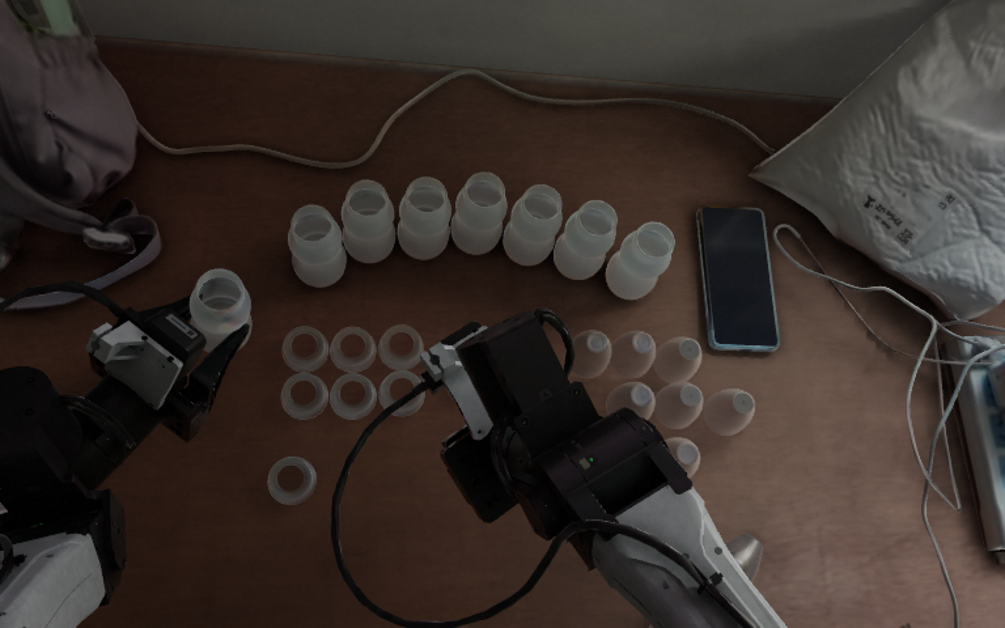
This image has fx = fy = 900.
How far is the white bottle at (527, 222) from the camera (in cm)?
86.2
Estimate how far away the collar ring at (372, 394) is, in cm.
86.1
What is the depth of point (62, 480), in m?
0.625
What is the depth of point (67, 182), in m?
0.825
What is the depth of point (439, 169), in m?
0.955
